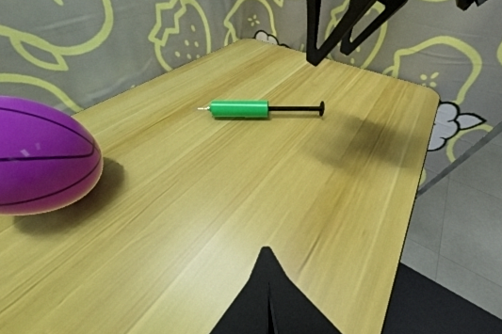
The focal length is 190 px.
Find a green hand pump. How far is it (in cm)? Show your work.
Pixel: (231, 107)
Opposite edges: (192, 108), (324, 108)
Apparent size = 324 - 192 = 132 px
Real size ≈ 26.1 cm
Distance = focal length × real size / apparent size = 190 × 26.1 / 132 = 37.6 cm
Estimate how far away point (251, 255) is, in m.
0.222
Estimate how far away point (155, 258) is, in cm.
21.8
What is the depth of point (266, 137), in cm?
34.4
